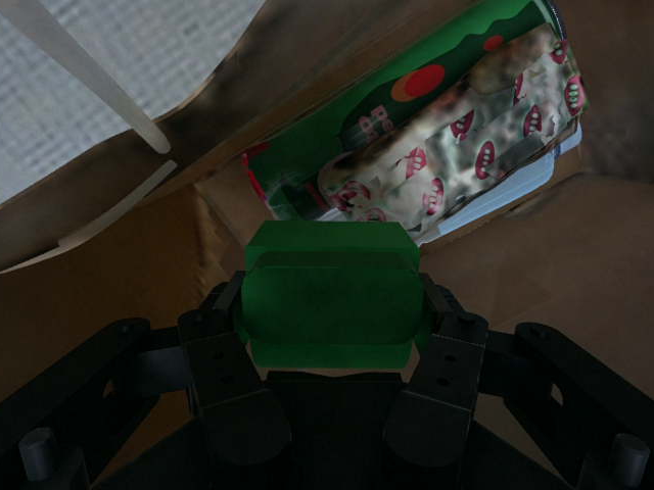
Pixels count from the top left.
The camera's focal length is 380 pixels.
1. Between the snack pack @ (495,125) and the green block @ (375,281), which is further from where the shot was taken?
The snack pack
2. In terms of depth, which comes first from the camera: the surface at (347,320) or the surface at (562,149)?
The surface at (347,320)
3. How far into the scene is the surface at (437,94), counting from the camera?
About 22.8 centimetres
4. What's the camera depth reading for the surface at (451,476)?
About 5.5 centimetres
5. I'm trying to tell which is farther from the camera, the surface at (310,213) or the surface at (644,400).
The surface at (310,213)
